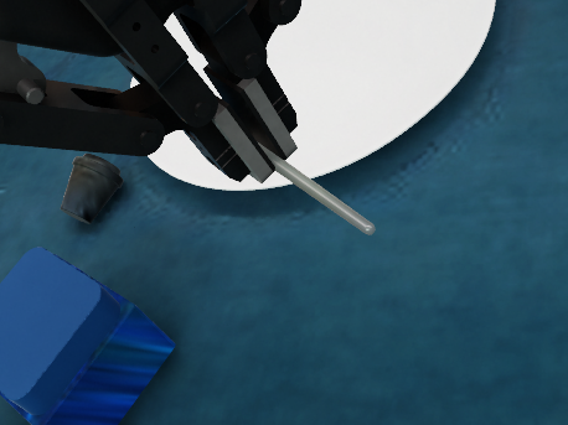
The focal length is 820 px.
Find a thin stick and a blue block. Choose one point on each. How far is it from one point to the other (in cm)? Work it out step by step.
Thin stick: pixel (330, 198), depth ≈ 25.1 cm
Blue block: pixel (83, 337), depth ≈ 34.6 cm
Offset across the image ≈ 10.5 cm
Depth offset = 34.6 - 25.1 = 9.5 cm
Straight-line distance = sqrt(offset across the image^2 + depth offset^2) = sqrt(10.5^2 + 9.5^2) = 14.2 cm
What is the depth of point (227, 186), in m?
0.401
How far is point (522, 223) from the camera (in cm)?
33.3
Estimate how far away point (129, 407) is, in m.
0.371
